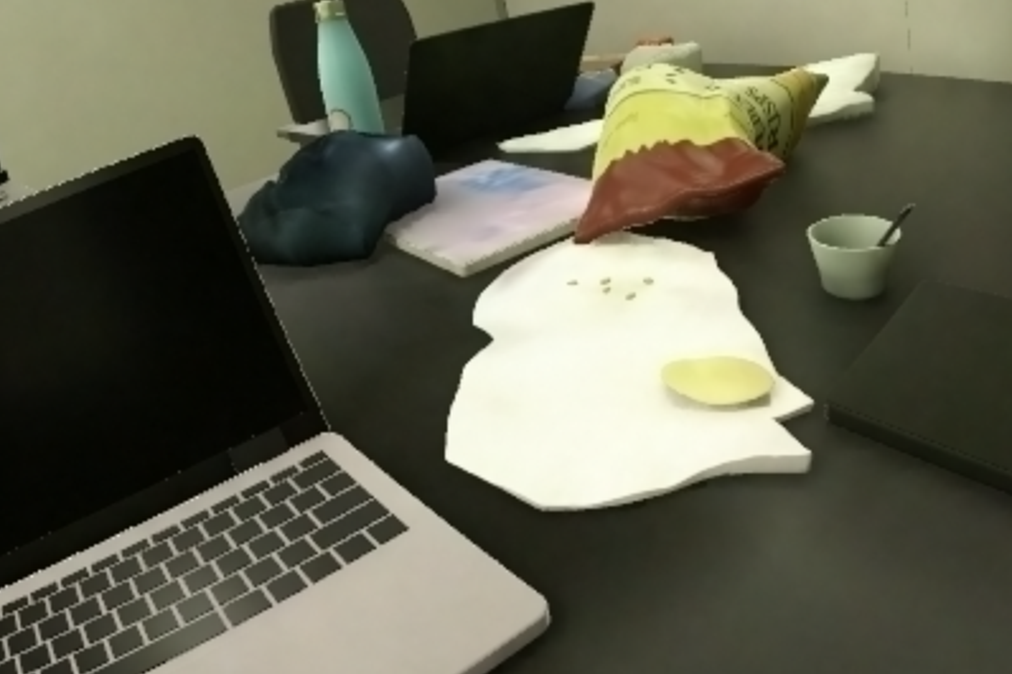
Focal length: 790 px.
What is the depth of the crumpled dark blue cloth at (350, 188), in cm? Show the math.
Real size ≈ 20.6 cm
Endpoints: (265, 264), (412, 134)
Size in pixels = sqrt((412 - 265)^2 + (264 - 134)^2) = 196 px
Distance from the camera = focal length * real size / size in pixels = 790 * 20.6 / 196 = 83.0 cm
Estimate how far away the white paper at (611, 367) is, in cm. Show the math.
Real size ≈ 19.7 cm
Endpoints: (457, 391), (762, 345)
Size in pixels = sqrt((762 - 457)^2 + (391 - 345)^2) = 308 px
Distance from the camera = focal length * real size / size in pixels = 790 * 19.7 / 308 = 50.5 cm
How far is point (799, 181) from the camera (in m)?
0.739
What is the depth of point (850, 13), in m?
1.135
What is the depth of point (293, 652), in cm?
30.4
